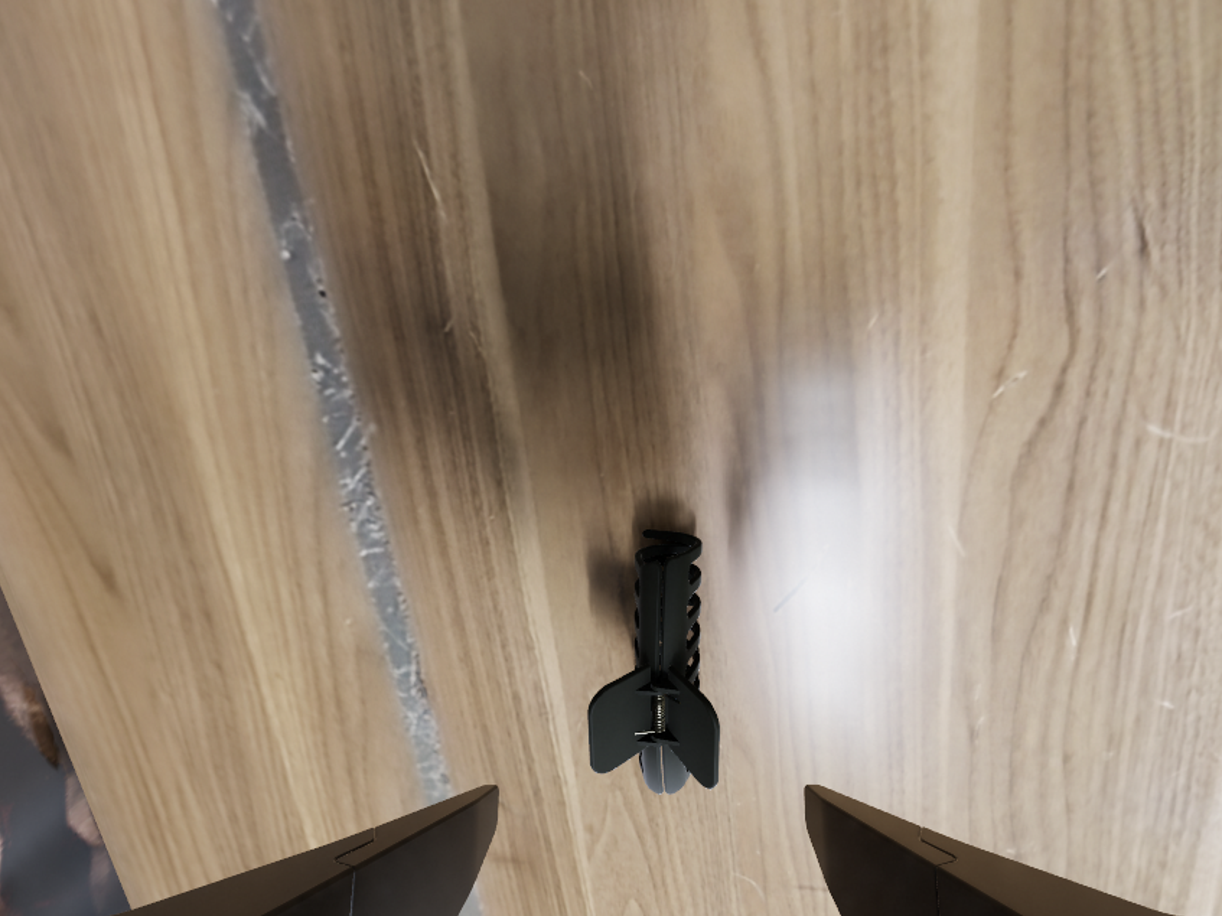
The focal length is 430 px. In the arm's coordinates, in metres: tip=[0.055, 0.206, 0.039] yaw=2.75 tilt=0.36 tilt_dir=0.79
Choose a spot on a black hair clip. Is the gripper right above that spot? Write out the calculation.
Black hair clip: pixel (645, 696)
Spot straight below the gripper: (669, 692)
Error right in the picture ~ -0.008 m
Error up in the picture ~ -0.006 m
Picture right, in the arm's axes = (cos(yaw), sin(yaw)) = (cos(2.75), sin(2.75)) = (-0.924, 0.382)
Picture up, in the arm's axes = (-sin(yaw), cos(yaw)) = (-0.382, -0.924)
Move = error right * picture right + error up * picture up = -0.008 * (-0.924, 0.382) + (-0.006) * (-0.382, -0.924) = (0.010, 0.002) m
New position = tip + move = (0.055, 0.206) + (0.010, 0.002) = (0.065, 0.208) m
Distance to move = sqrt(0.010**2 + 0.002**2) = 0.010 m
Lined up (within 0.02 m)? 0.010 < 0.02, so yes
